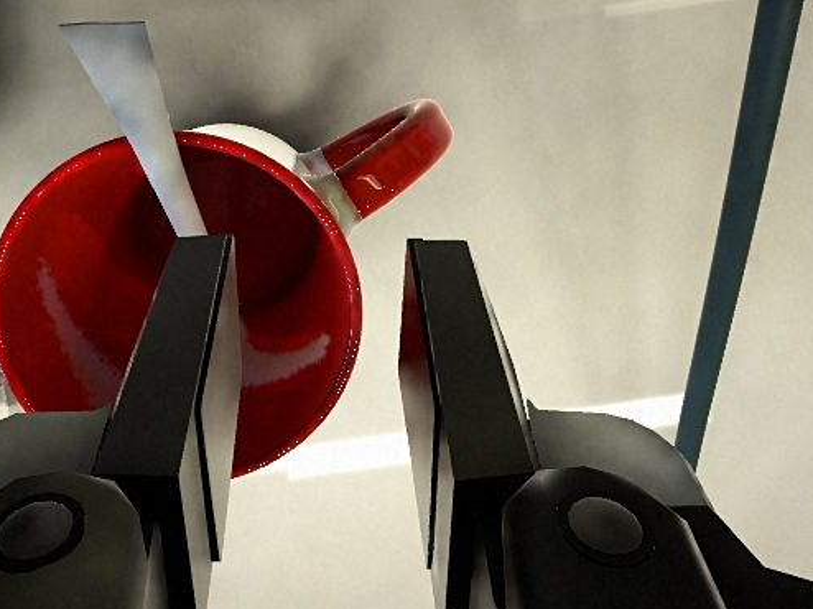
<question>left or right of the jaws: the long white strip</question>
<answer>left</answer>
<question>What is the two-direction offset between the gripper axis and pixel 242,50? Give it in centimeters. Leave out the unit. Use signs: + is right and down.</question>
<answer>(-3.1, 1.6)</answer>
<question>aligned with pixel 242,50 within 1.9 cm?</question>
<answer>No</answer>
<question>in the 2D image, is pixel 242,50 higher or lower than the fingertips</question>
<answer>Higher</answer>
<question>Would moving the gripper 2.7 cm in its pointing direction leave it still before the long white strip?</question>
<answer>Yes</answer>
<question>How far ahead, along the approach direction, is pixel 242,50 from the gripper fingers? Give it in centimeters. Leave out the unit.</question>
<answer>19.5</answer>
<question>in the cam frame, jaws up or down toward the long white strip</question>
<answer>up</answer>
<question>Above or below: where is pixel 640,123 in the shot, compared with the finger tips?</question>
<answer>Above</answer>
